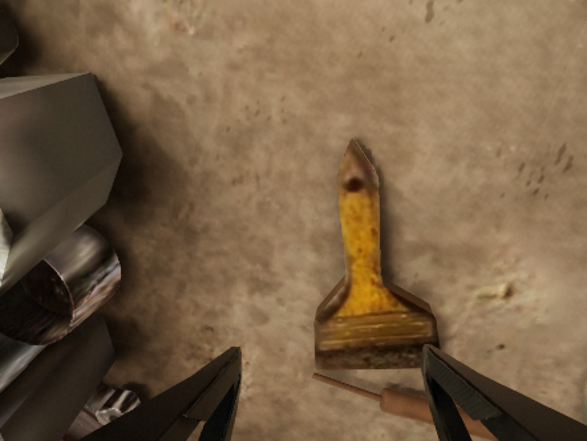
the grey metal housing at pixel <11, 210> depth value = 7 inches.
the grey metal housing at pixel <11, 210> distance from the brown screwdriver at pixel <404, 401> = 12 inches.
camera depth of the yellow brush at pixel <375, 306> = 9 inches.
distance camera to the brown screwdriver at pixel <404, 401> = 10 inches.
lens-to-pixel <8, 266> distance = 7 inches.
